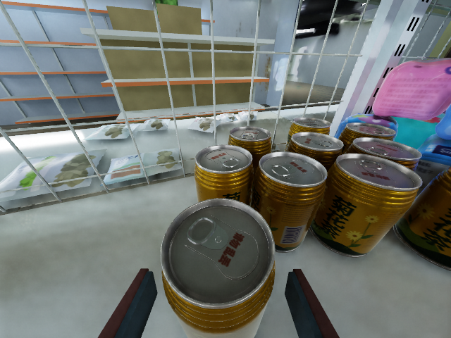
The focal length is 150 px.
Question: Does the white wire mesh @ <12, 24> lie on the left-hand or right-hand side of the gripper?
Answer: It's left for the white wire mesh @ <12, 24>.

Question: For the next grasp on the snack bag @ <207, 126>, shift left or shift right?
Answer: Left, that's it.

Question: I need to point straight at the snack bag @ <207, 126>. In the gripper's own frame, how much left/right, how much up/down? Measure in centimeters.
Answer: You'd move 4.7 centimeters left and 6.0 centimeters up.

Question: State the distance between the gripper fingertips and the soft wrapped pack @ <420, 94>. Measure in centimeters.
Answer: Roughly 37.5 centimeters.

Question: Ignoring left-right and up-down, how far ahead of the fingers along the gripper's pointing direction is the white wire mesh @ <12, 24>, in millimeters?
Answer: 95 millimeters forward.

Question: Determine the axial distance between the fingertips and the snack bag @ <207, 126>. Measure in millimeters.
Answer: 364 millimeters forward.

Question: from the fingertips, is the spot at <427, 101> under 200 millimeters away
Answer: no

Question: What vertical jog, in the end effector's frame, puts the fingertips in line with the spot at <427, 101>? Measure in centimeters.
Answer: The gripper should go 11.1 centimeters up.

